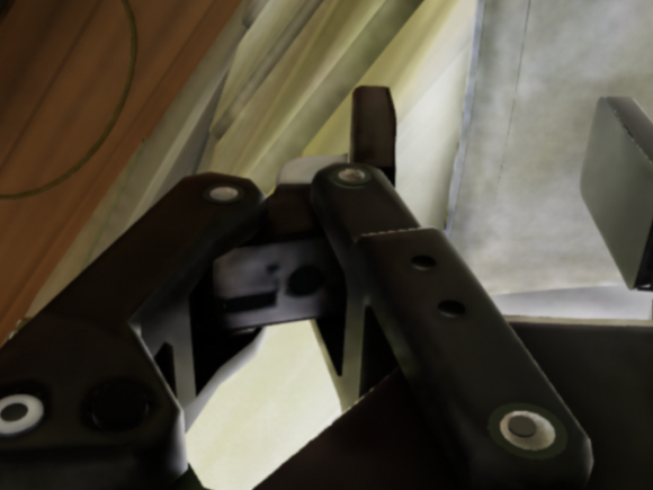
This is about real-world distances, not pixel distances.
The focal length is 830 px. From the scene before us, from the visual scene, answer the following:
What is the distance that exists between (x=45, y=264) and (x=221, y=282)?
136.2 cm

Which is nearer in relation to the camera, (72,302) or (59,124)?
(72,302)

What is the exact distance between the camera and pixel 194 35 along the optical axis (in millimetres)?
1166

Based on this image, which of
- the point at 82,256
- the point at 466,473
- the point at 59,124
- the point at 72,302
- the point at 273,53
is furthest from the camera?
the point at 59,124

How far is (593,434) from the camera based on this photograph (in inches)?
3.32

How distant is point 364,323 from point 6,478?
4.4 cm

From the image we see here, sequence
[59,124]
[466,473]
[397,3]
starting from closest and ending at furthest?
[466,473]
[397,3]
[59,124]

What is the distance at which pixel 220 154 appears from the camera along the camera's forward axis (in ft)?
1.393

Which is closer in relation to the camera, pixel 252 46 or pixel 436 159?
pixel 436 159

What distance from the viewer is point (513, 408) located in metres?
0.077

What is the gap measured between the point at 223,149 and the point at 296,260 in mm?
312

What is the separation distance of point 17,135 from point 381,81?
3.751ft

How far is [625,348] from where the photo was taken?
9.7cm

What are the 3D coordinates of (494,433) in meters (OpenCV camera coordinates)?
(0.015, 0.017, 0.074)

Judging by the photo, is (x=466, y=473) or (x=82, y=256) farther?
(x=82, y=256)

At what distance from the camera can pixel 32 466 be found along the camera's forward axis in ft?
0.250

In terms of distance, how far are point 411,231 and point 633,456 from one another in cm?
3.6

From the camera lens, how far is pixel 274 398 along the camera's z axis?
0.906ft

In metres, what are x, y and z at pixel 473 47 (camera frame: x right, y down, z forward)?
(0.035, -0.047, 0.195)

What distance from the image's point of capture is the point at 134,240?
10.6 cm

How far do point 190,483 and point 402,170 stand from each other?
146 mm

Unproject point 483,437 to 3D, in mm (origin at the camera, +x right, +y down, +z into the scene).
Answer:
(14, 17, 74)

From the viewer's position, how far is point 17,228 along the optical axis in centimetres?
136.3
